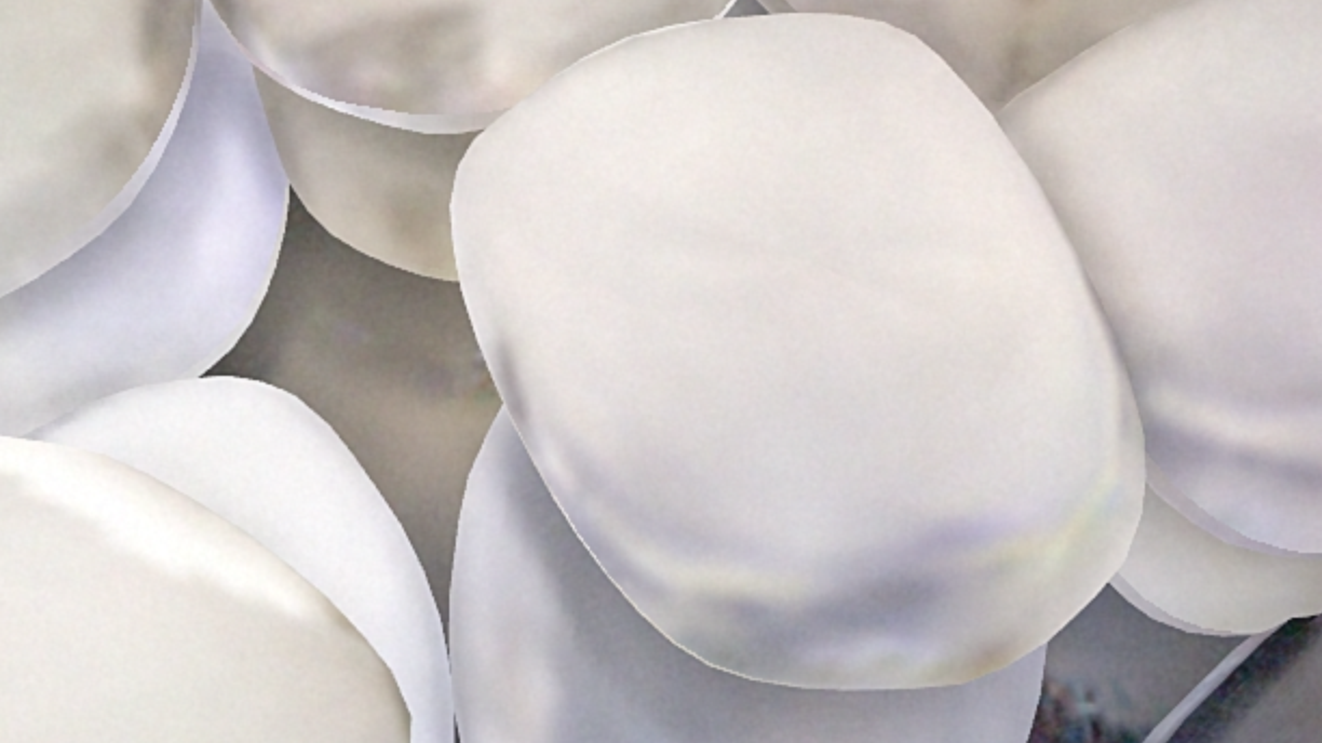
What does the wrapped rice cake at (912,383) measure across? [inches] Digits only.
3.0

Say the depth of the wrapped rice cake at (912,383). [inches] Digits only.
7.1

